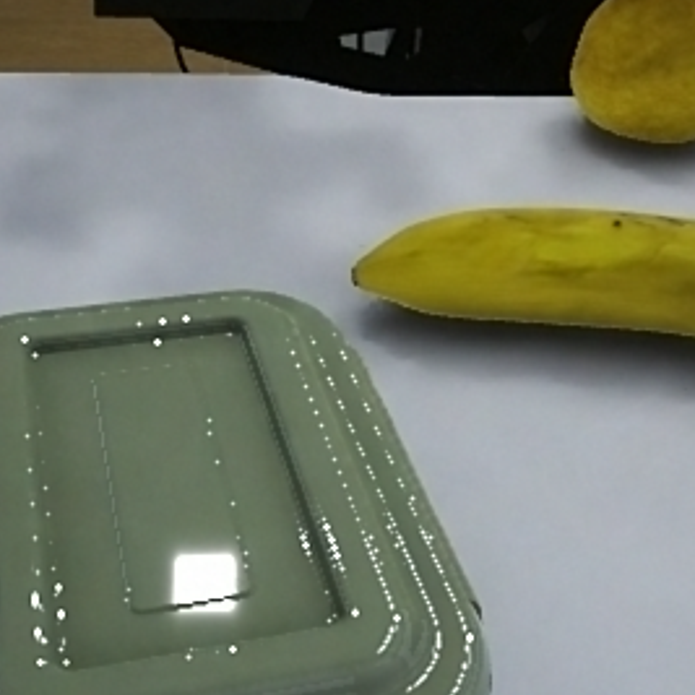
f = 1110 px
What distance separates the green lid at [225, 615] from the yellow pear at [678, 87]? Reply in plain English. Between the green lid at [225, 615] and the yellow pear at [678, 87], the distance is 35.3 cm.
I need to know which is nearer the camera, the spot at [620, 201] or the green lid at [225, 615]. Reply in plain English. Looking at the spot at [620, 201] and the green lid at [225, 615], what sits nearer the lens is the green lid at [225, 615].
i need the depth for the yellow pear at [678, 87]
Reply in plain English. The yellow pear at [678, 87] appears at a camera distance of 46.7 cm.
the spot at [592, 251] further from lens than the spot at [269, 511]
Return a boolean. true
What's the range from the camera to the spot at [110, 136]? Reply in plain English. The spot at [110, 136] has a depth from the camera of 47.9 cm.
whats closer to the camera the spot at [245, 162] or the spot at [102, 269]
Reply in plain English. In the depth comparison of the spot at [245, 162] and the spot at [102, 269], the closer one is the spot at [102, 269].
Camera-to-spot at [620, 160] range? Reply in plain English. The camera sees the spot at [620, 160] at a depth of 48.4 cm.
